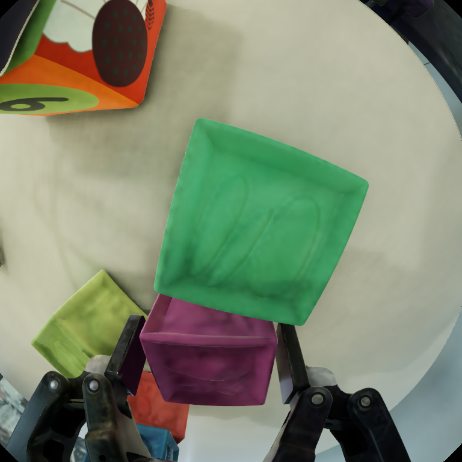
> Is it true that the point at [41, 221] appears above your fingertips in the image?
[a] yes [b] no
a
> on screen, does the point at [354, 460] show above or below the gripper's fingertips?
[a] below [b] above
a
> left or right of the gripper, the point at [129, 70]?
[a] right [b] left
b
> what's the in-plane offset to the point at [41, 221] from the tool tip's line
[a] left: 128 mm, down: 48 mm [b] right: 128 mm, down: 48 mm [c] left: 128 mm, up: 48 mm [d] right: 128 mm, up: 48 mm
c
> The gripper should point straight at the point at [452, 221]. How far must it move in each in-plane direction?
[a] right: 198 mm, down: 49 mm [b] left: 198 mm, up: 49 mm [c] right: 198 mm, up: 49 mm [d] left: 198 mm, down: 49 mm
c
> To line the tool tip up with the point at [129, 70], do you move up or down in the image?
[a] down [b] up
b
